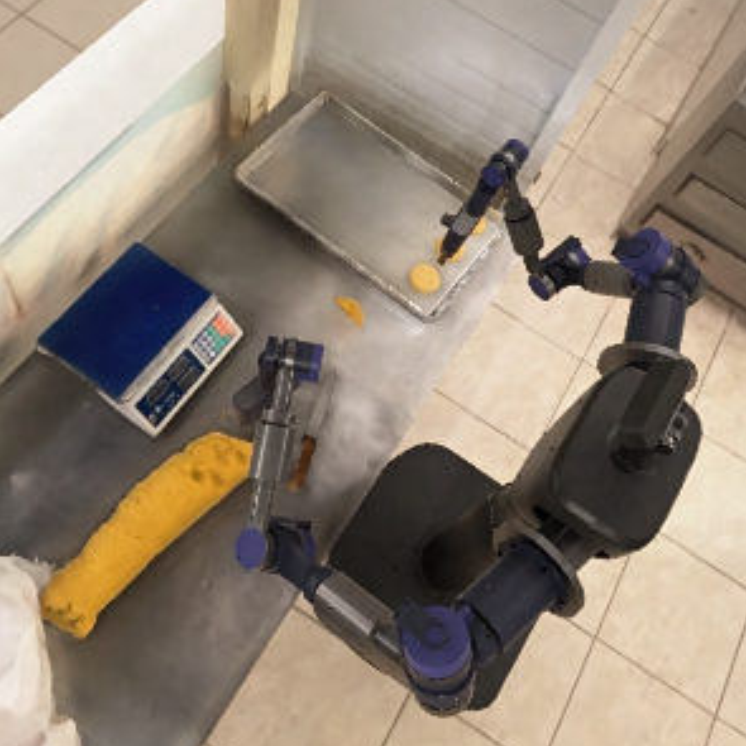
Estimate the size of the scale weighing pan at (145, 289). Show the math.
True size ≈ 32.0 cm
Edges: (78, 375), (174, 268)
Size in the image = sqrt((174 - 78)^2 + (375 - 268)^2) = 144 px
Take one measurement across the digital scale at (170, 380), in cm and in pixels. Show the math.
True size ≈ 32.8 cm
Edges: (126, 416), (229, 313)
Size in the image = sqrt((229 - 126)^2 + (416 - 313)^2) = 146 px
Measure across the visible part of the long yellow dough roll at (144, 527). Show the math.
True size ≈ 12.6 cm
Edges: (120, 503), (164, 547)
Size in the image = sqrt((164 - 120)^2 + (547 - 503)^2) = 62 px
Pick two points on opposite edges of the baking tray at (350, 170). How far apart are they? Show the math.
True size ≈ 63.7 cm
Edges: (278, 129), (472, 272)
Size in the image = sqrt((472 - 278)^2 + (272 - 129)^2) = 241 px
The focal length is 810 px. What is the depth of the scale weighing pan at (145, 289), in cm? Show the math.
Depth = focal length * true size / size in the image = 810 * 32.0 / 144 = 180.0 cm
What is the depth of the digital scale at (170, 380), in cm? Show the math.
Depth = focal length * true size / size in the image = 810 * 32.8 / 146 = 182.0 cm
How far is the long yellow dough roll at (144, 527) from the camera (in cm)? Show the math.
Depth = focal length * true size / size in the image = 810 * 12.6 / 62 = 164.6 cm
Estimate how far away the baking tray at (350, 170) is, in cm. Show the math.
Depth = focal length * true size / size in the image = 810 * 63.7 / 241 = 214.1 cm
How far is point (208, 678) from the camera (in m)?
1.590
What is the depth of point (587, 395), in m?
1.351
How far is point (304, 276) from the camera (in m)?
2.016
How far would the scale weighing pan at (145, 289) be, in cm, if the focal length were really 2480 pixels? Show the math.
Depth = focal length * true size / size in the image = 2480 * 32.0 / 144 = 551.1 cm
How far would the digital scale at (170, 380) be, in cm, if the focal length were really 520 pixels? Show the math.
Depth = focal length * true size / size in the image = 520 * 32.8 / 146 = 116.8 cm
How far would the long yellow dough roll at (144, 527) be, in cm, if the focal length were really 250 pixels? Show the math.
Depth = focal length * true size / size in the image = 250 * 12.6 / 62 = 50.8 cm
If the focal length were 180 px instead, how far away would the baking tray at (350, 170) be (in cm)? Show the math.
Depth = focal length * true size / size in the image = 180 * 63.7 / 241 = 47.6 cm
